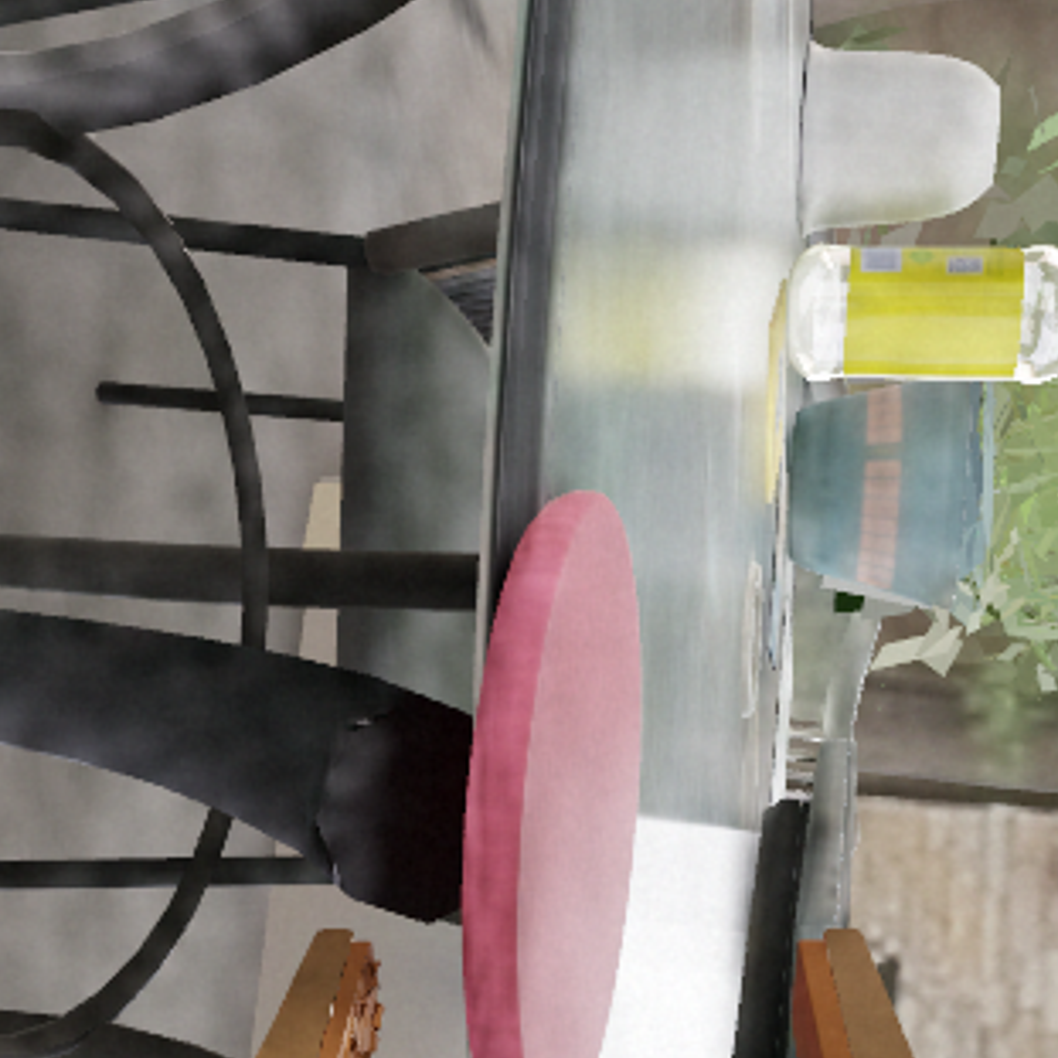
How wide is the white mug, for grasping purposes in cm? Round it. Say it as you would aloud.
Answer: ten centimetres
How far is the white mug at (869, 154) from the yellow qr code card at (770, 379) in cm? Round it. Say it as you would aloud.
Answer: twenty centimetres
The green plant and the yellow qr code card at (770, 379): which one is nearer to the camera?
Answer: the yellow qr code card
